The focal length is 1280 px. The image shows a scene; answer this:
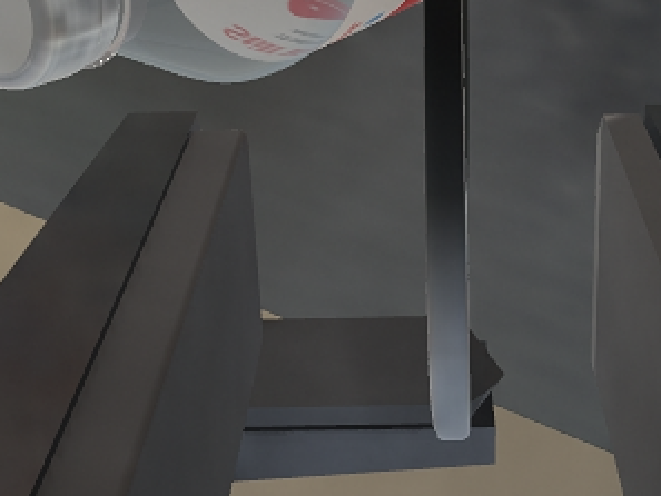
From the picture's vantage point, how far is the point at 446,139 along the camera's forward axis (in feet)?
0.25

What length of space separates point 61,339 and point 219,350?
1.2 cm

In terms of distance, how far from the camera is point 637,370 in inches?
2.38

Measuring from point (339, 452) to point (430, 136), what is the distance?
4.9 centimetres

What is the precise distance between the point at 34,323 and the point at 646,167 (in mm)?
31

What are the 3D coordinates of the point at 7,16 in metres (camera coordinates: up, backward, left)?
(0.039, -0.217, 0.054)

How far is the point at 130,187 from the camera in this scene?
2.55 inches

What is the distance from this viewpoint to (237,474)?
0.12 metres

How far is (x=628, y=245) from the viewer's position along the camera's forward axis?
0.204 ft

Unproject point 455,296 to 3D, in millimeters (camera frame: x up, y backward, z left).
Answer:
(-3, -75, -7)

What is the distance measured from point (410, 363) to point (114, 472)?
3.08 inches

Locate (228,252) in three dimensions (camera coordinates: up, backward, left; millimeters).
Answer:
(0, -66, 5)

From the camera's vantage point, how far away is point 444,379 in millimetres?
78

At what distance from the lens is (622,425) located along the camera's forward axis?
0.215 feet

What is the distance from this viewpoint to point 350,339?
125 mm

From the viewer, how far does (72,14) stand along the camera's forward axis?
216mm

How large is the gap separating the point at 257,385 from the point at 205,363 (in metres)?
0.06
